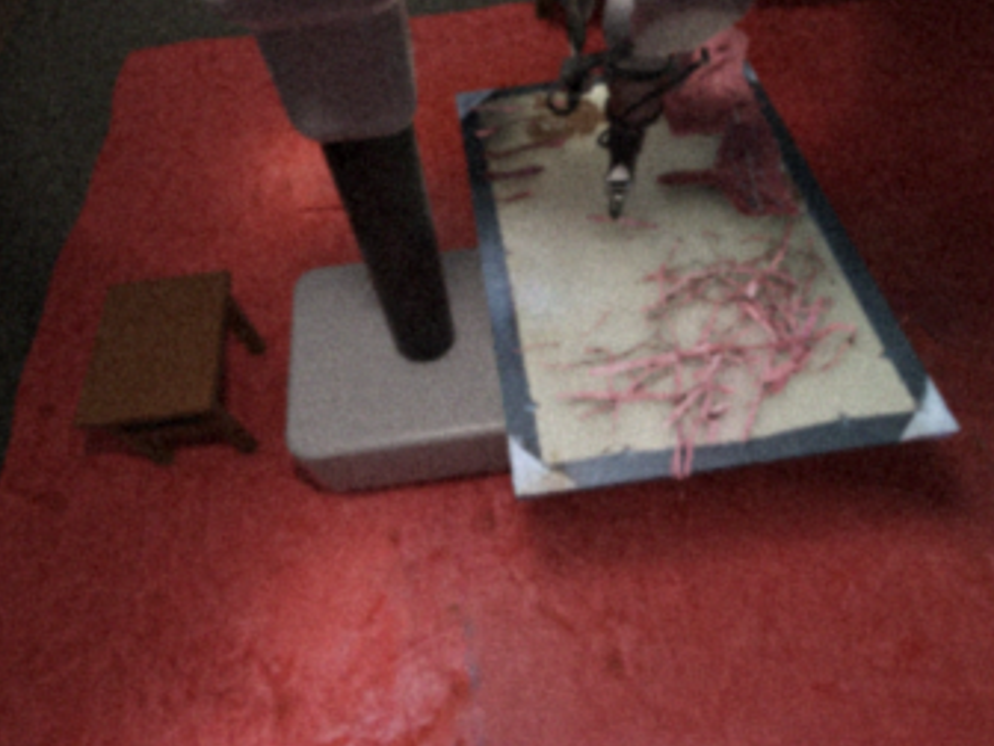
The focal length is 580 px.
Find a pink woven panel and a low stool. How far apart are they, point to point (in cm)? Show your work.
Pink woven panel: pixel (729, 158), depth ≈ 101.8 cm
Low stool: pixel (119, 395), depth ≈ 116.0 cm
Difference across the image ≈ 124.3 cm
Depth difference = 116.0 − 101.8 = 14.2 cm
Straight-line distance = √(difference across the image² + depth difference²) = √(124.3² + 14.2²) = 125.1 cm
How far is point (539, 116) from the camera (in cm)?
113.5
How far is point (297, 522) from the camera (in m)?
1.29
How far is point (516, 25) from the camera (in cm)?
222.9
